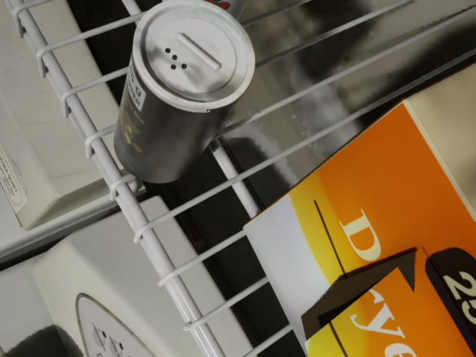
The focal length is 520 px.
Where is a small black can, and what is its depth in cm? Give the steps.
Location: (161, 127)
Opposite edges: (125, 81), (237, 103)
Apparent size = √((237 − 125)² + (103 − 81)²) = 114 px
True size ≈ 4.1 cm
Depth = focal length × true size ÷ apparent size = 520 × 4.1 ÷ 114 = 18.7 cm
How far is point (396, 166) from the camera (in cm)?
14.6
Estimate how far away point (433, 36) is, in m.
0.46
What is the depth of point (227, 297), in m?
1.30
